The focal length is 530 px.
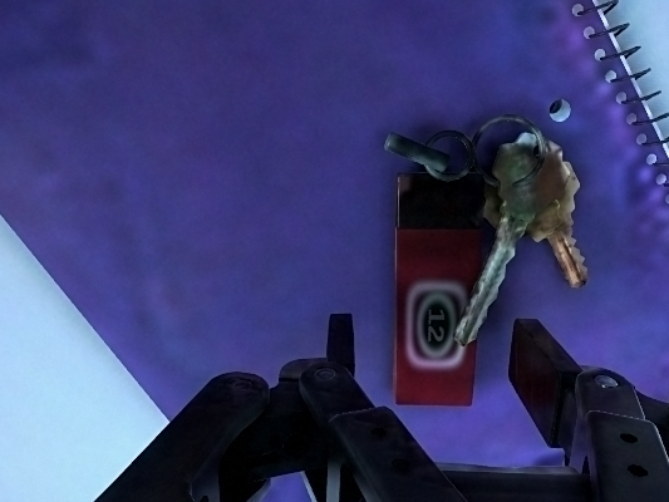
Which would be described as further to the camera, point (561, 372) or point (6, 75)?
point (6, 75)

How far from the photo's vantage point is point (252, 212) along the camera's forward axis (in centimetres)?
18.3

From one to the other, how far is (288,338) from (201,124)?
82 millimetres

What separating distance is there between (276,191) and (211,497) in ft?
0.352

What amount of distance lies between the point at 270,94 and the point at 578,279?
12.2cm

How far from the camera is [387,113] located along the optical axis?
173 mm

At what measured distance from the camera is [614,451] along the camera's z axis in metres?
0.089

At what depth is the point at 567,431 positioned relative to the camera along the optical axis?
0.416 ft

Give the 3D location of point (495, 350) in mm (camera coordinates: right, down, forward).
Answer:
(59, 37, 194)

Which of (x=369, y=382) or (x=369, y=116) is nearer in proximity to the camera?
(x=369, y=116)

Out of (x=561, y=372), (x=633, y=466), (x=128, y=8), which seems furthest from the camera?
(x=128, y=8)

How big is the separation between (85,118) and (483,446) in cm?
18.8

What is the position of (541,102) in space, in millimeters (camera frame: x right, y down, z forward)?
(67, -48, 171)

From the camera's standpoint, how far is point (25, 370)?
21.2 centimetres

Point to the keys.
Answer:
(537,196)

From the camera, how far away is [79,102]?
0.175 metres

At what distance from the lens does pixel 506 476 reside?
9.3cm

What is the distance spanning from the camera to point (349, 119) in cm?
17.4
